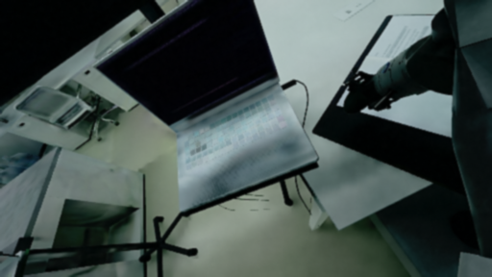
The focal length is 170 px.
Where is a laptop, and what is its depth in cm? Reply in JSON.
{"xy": [206, 87], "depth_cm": 42.9}
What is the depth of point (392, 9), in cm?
58.0
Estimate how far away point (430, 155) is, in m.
0.369
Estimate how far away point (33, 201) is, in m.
1.014
